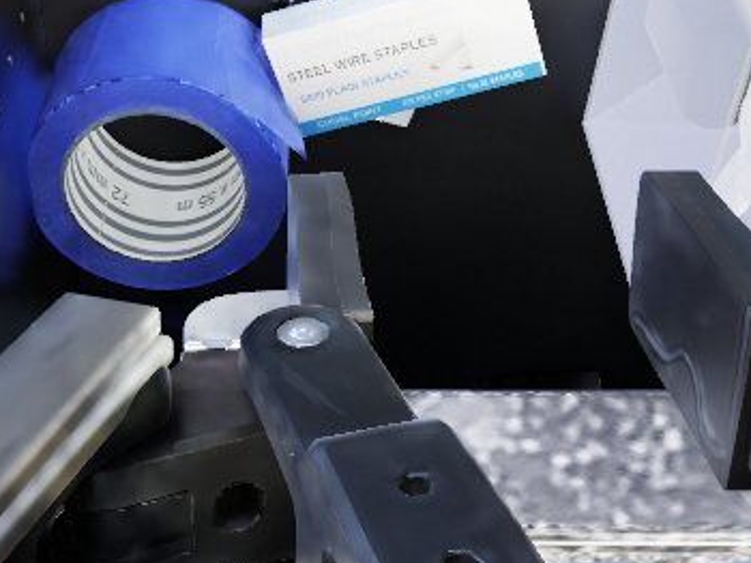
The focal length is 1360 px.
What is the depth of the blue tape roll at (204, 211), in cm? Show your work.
True size ≈ 13.3 cm
Edges: (123, 283), (217, 2)
Size in the image = √((217 - 123)² + (283 - 2)²) = 296 px
Distance from the camera = focal length × true size / size in the image = 1360 × 13.3 / 296 = 61.1 cm
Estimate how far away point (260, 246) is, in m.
0.60
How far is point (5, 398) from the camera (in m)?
0.11
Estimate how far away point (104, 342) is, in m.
0.12
